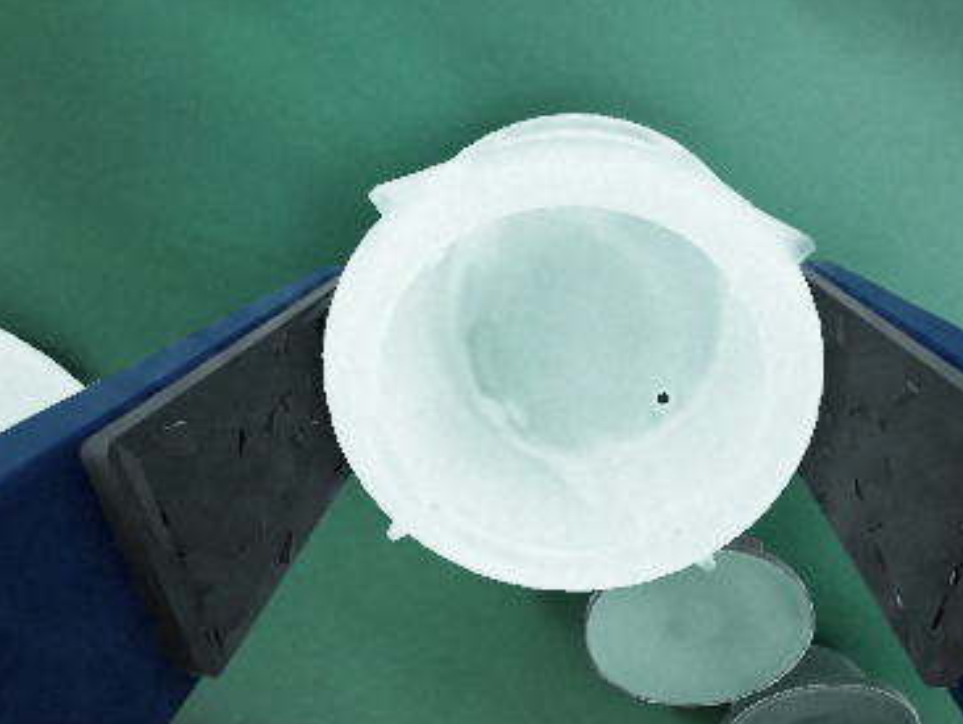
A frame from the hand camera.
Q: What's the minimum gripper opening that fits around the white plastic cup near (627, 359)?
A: Roughly 6.0 cm
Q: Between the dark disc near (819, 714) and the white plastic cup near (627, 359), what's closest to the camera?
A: The white plastic cup
